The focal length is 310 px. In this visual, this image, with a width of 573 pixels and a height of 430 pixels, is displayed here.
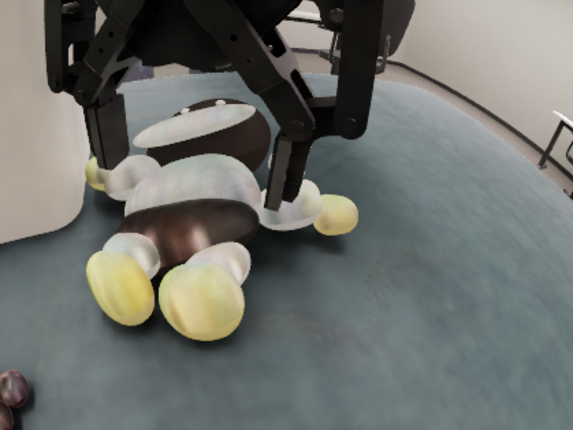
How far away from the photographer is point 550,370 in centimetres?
15.1

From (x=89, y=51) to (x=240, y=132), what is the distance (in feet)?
0.338

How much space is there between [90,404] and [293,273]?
0.129 metres

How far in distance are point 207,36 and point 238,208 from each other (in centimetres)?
8.0

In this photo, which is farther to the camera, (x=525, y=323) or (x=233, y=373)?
(x=525, y=323)

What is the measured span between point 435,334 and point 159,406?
15.4 centimetres

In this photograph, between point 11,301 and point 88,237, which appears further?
point 88,237

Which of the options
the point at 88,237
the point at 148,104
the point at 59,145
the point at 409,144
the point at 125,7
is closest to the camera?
the point at 125,7

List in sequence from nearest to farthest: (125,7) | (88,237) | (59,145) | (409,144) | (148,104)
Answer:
(125,7) < (59,145) < (88,237) < (148,104) < (409,144)

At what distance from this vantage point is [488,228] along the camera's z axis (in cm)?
26.6

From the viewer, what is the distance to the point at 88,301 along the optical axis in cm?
13.9

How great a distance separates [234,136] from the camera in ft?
0.612

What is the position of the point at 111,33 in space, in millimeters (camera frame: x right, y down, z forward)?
(-64, -73, 95)

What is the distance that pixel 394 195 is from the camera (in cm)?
26.9

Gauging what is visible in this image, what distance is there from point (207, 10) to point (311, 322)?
14.7 centimetres

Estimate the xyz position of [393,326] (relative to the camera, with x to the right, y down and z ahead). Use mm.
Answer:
(62, 61, 163)

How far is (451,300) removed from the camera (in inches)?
7.32

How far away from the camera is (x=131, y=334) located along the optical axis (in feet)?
0.432

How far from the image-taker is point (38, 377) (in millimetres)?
101

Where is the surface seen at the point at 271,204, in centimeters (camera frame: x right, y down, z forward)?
(-0.7, -0.5, 13.9)

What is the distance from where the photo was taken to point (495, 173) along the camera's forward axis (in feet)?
1.260

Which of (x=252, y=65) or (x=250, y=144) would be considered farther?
(x=250, y=144)

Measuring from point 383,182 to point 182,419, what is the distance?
24.9cm
